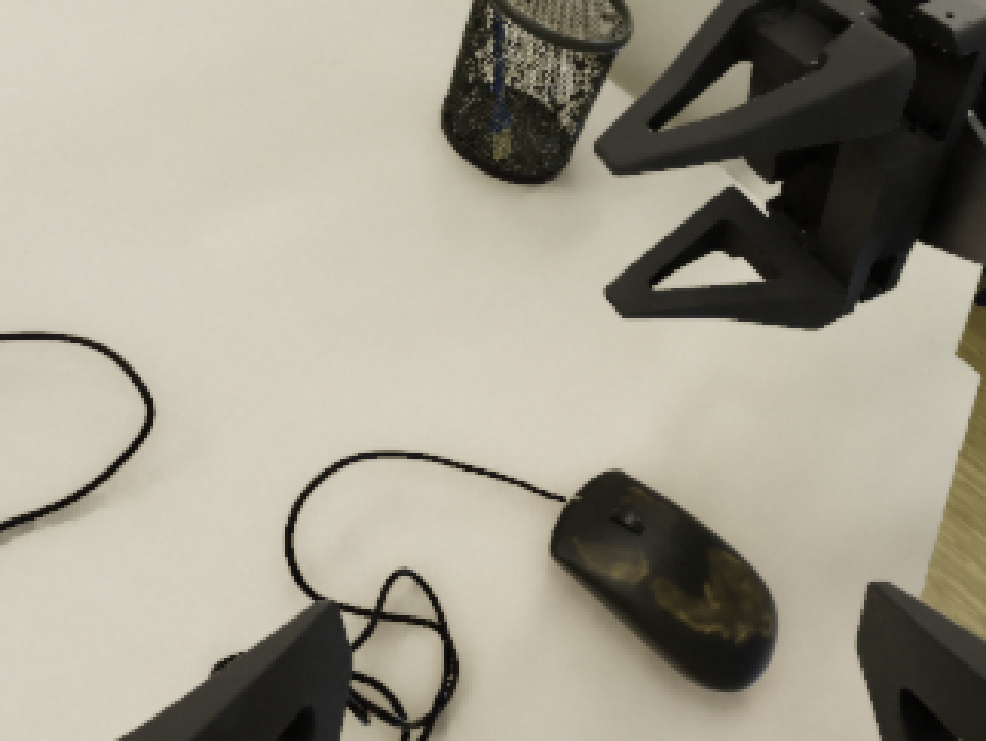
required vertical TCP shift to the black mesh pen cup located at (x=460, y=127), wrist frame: Up 1.3 in.
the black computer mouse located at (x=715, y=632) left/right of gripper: Right.
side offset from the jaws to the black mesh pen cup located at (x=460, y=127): Left 2.9 in.
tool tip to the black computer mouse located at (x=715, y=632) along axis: 5.1 in.
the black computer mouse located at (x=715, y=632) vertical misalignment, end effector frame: Down 5.3 in.
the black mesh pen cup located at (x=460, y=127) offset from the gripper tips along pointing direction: 14.0 in.
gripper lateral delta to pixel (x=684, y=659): Right 1.5 in.
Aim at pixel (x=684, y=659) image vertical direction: Down.
